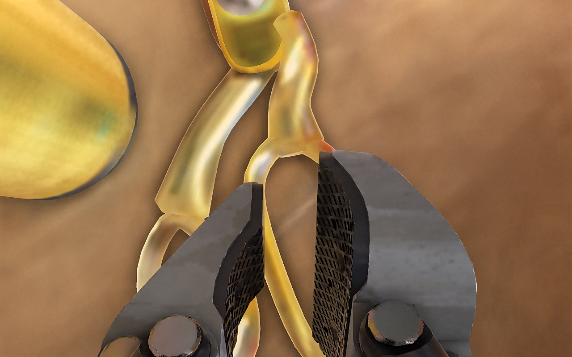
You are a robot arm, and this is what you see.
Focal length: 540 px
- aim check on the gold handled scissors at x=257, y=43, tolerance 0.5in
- No
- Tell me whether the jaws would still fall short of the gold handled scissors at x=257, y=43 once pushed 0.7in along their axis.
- Yes
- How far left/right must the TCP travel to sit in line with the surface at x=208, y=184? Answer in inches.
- Left: 1in
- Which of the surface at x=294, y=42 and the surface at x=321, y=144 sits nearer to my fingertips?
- The surface at x=321, y=144
